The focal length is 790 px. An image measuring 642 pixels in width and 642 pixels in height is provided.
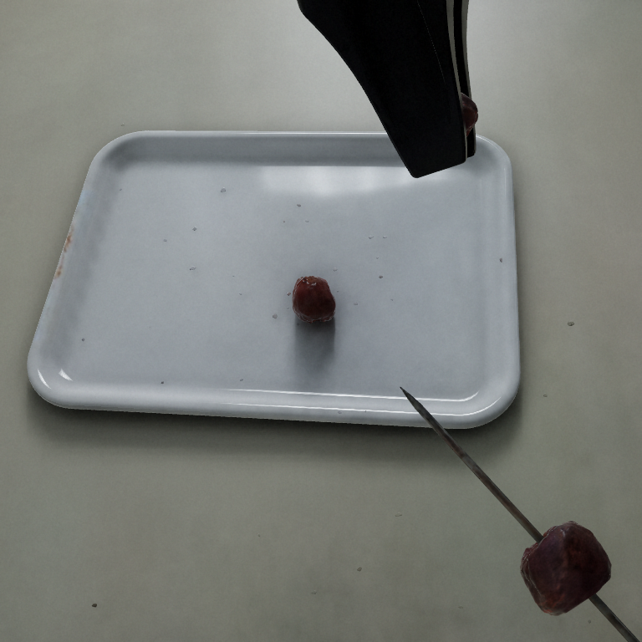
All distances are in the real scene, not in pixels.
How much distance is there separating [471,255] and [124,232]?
206mm

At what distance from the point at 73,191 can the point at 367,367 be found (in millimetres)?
229

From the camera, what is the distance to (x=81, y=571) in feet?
1.234

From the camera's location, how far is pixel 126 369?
0.428m

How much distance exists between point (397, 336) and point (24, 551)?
21.5 cm

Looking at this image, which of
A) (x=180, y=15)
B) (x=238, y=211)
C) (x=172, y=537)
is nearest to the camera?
(x=172, y=537)

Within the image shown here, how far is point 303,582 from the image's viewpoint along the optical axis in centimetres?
36.4

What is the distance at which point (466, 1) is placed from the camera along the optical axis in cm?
30.4

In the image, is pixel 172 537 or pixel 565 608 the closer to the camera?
pixel 565 608

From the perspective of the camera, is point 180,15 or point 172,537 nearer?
point 172,537

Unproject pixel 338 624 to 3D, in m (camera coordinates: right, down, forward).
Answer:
(0.008, 0.135, 0.353)

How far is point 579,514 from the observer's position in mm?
368

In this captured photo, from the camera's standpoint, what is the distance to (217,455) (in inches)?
15.78

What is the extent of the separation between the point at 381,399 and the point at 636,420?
0.125 metres

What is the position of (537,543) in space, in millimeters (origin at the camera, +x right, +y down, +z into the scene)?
(70, 72, 256)

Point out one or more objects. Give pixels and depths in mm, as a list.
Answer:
- red date (468,104): 287 mm
- metal skewer (419,407): 266 mm

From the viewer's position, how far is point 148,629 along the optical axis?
35.9 centimetres

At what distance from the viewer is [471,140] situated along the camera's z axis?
0.305m
